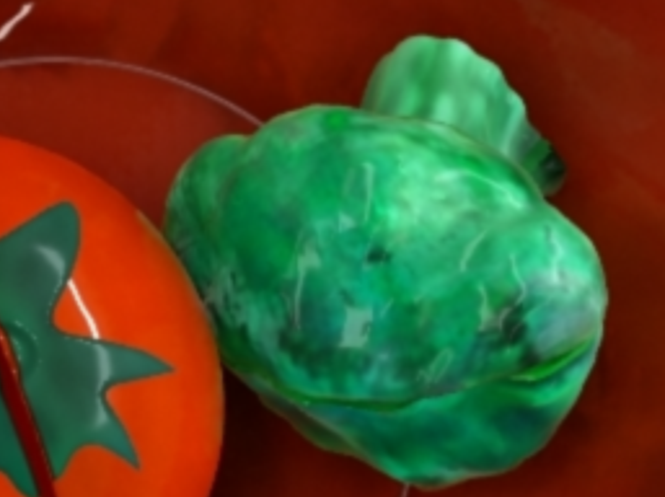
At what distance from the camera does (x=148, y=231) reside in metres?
0.23

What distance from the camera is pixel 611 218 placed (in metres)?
0.27

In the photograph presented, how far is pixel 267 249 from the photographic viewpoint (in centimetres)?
23.5

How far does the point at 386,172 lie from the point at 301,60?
2.27 inches

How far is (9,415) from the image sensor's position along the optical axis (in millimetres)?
213

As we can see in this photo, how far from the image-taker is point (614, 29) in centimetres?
26.9

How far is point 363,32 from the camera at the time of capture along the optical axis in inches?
11.20

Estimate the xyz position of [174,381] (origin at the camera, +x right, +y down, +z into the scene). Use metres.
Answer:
(-0.017, 0.014, 0.224)

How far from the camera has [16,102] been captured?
275 millimetres

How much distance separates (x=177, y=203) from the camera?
249 mm

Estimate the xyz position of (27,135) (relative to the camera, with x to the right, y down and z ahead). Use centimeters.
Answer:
(-4.0, -1.5, 27.4)
